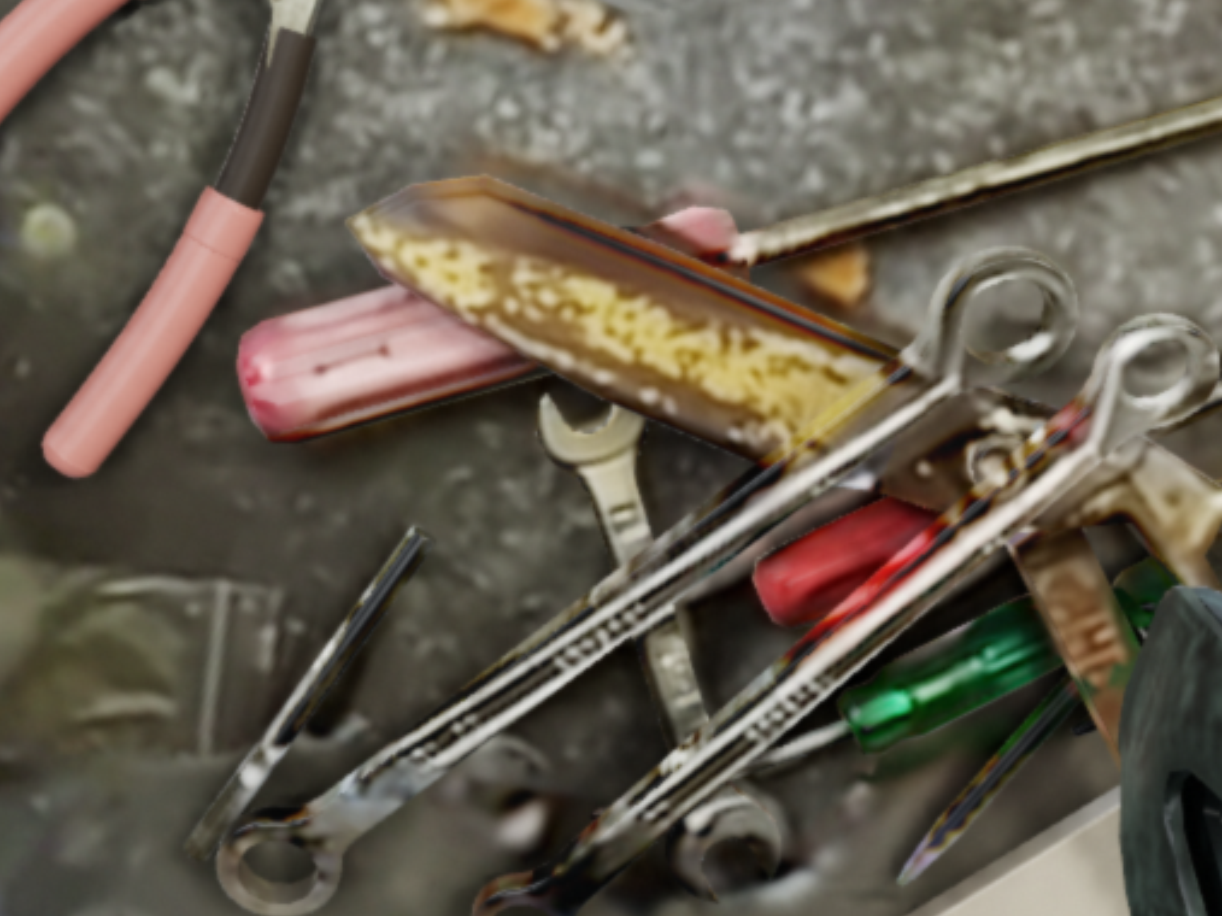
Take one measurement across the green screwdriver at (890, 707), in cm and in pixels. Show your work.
Physical span ≈ 1.6 cm
Opposite edges: (874, 675), (907, 739)
Apparent span = √((907 − 874)² + (739 − 675)²) = 72 px
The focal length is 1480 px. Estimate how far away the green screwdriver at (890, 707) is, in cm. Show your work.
Distance from the camera = focal length × physical span ÷ apparent span = 1480 × 1.6 ÷ 72 = 32.9 cm
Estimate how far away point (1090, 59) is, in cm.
32.9
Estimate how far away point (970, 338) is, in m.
0.339
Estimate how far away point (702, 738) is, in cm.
32.9
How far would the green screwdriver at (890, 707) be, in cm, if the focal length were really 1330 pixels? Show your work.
Distance from the camera = focal length × physical span ÷ apparent span = 1330 × 1.6 ÷ 72 = 29.6 cm
